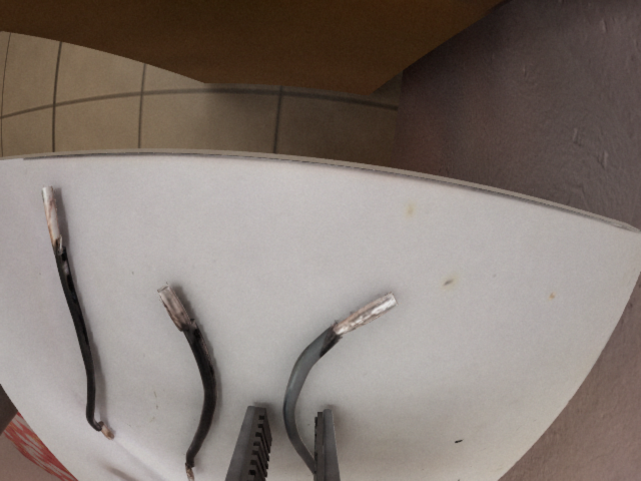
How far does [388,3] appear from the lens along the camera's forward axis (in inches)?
7.11

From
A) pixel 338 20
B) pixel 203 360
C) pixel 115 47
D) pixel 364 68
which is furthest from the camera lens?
pixel 364 68

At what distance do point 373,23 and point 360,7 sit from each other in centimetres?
3.8

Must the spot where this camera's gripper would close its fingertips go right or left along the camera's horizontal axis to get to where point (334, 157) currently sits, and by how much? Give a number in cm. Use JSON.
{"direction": "right", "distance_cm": 4.9}

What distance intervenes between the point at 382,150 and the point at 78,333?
31.19 inches

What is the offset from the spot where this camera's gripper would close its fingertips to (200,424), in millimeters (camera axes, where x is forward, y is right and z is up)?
(2, -41, -6)

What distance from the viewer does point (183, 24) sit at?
0.806ft

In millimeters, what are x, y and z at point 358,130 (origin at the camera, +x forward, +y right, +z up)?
(762, 101, 295)

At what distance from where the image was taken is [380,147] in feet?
2.550

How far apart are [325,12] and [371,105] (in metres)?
0.556

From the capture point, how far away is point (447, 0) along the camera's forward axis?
0.152 m

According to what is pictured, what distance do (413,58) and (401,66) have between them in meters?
0.056

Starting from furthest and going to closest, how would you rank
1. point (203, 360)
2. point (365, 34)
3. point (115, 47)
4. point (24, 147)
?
point (24, 147), point (115, 47), point (365, 34), point (203, 360)

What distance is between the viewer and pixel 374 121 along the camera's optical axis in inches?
29.61

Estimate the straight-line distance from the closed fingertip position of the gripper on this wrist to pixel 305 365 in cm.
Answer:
3.8

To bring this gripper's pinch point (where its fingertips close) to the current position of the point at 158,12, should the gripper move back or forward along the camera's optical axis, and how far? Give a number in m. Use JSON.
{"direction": "forward", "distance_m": 0.096}

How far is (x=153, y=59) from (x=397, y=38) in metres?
0.406

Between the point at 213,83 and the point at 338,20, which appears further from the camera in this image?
the point at 213,83

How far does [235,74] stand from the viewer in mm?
578

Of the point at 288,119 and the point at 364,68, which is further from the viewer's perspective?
the point at 288,119

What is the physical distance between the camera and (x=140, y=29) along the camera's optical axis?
0.789 ft

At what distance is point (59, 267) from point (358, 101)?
780 millimetres

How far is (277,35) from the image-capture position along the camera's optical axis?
0.977 ft

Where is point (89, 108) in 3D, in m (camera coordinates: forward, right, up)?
(0.711, -0.762, 0.435)

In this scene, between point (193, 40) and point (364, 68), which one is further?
point (364, 68)

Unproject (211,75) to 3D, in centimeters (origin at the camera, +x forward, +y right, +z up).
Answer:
(58.9, -25.2, 38.2)

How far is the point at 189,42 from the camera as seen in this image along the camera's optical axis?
0.318 meters
